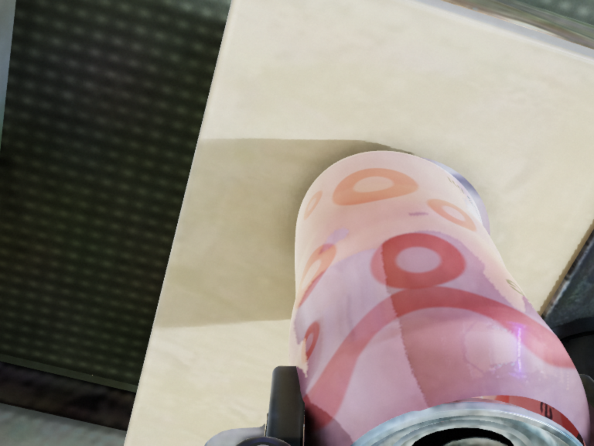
What's the distance from my viewpoint to the spot at pixel (224,251)?
A. 5.2 cm
B. 24.1 cm
C. 14.5 cm
D. 8.7 cm
B.

The spot at pixel (220,145): more than 50 cm from the lens or not?
A. No
B. Yes
A.

What's the range from the camera to the spot at pixel (161,102)?
A. 151.5 cm
B. 100.2 cm
B.

When you look at this picture and think about how far things are from the camera, which would you say is nearer, the spot at pixel (15,273) or the spot at pixel (314,177)?
A. the spot at pixel (314,177)
B. the spot at pixel (15,273)
A.

Is the distance from the camera to the spot at pixel (474,329) smaller than the distance from the camera to the spot at pixel (331,227)?
A. No
B. Yes
B.

